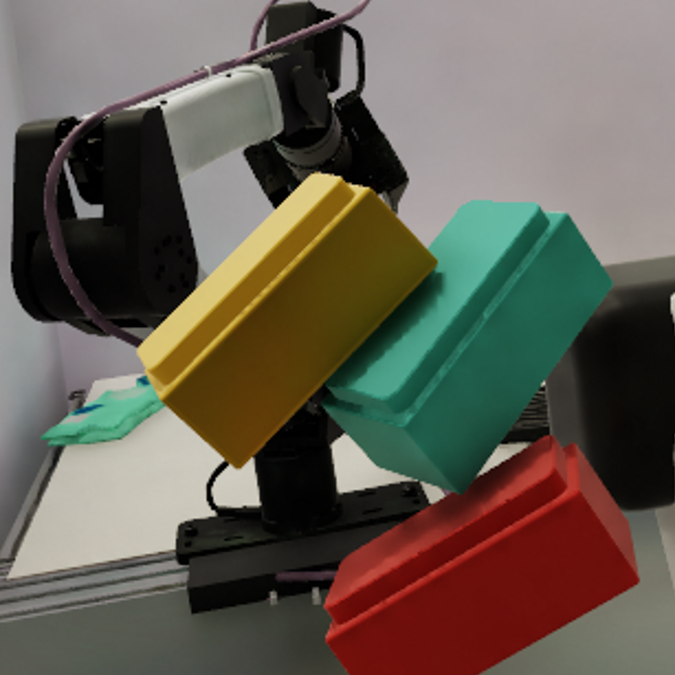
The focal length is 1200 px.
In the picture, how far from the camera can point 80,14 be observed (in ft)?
5.36

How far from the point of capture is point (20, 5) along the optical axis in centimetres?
162.7

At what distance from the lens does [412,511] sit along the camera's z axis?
950 mm

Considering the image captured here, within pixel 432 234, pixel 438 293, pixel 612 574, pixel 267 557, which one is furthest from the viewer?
pixel 432 234

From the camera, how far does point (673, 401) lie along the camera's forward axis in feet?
0.98

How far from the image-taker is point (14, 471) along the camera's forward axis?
4.434 feet

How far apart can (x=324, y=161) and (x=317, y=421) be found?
0.732 ft

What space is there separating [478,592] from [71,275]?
498 mm

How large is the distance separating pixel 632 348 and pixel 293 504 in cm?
67.0

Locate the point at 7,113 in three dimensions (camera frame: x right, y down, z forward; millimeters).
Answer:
(-415, -283, 1540)

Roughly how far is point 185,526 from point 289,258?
74.1 centimetres

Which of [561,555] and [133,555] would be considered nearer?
[561,555]

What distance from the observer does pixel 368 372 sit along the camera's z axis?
26.0cm

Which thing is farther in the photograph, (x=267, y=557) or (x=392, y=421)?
(x=267, y=557)

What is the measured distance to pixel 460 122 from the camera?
1702 millimetres

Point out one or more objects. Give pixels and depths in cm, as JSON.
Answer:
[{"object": "green socks", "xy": [135, 403], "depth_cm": 149.5}, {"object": "toy brick", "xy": [440, 379], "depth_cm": 25.1}]

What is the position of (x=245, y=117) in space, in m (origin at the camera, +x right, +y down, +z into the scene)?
(-0.065, -0.157, 0.857)

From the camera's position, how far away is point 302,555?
2.991 ft
